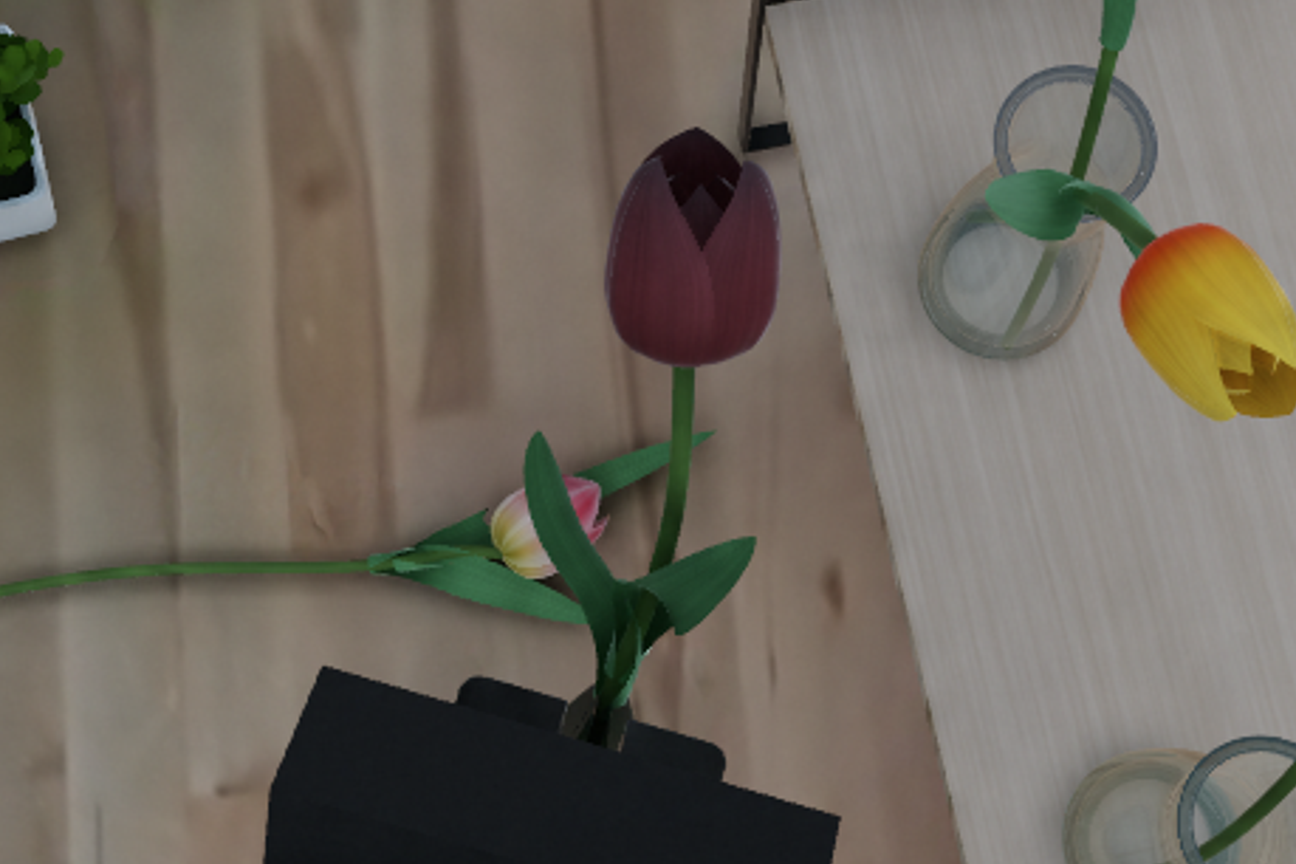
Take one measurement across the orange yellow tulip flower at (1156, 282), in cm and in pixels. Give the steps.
Physical size ≈ 2.8 cm
Edges: (1121, 317), (1213, 226)
Size in the image = √((1213 - 1121)² + (317 - 226)²) = 129 px
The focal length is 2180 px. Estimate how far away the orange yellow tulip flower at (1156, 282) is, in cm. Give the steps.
Depth = focal length × physical size / size in the image = 2180 × 2.8 / 129 = 47.3 cm
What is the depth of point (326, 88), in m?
0.922
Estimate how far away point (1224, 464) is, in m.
0.747
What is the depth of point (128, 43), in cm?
92.3
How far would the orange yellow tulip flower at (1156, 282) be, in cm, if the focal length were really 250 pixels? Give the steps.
Depth = focal length × physical size / size in the image = 250 × 2.8 / 129 = 5.4 cm
